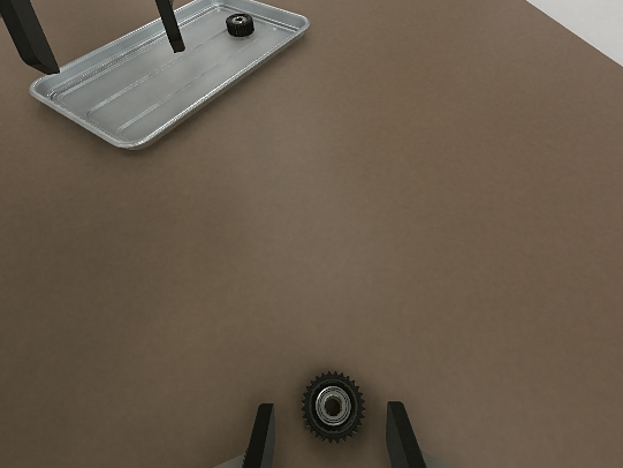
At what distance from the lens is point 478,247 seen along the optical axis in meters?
0.195

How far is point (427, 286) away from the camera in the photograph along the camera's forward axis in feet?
0.596

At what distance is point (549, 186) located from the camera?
0.722ft

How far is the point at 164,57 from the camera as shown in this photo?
1.066ft

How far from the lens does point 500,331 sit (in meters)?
0.166

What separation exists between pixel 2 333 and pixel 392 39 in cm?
39.7

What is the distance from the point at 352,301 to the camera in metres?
0.178

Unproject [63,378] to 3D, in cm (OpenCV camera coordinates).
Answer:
(-12.3, 7.2, 16.1)

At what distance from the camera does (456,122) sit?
10.23 inches

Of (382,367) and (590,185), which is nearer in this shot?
(382,367)

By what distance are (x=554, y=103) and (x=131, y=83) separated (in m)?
0.379

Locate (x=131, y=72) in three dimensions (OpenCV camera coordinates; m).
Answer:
(-0.173, -0.156, 0.311)

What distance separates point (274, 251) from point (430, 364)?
0.351ft

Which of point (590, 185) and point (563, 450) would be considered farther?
point (590, 185)

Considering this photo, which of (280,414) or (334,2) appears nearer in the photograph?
(280,414)

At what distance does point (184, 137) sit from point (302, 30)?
0.559 ft

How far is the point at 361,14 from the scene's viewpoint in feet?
1.211
